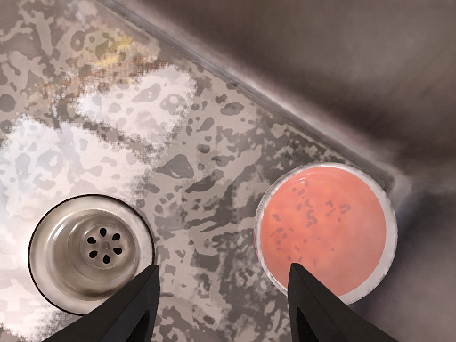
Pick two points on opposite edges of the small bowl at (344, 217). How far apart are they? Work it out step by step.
Actual size ≈ 12.0 cm
Edge pixels: (254, 221), (397, 240)
Size in pixels = √((397 - 254)² + (240 - 221)²) = 144 px
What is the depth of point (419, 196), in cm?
27.1
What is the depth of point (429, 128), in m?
0.20
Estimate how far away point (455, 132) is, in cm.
18.6
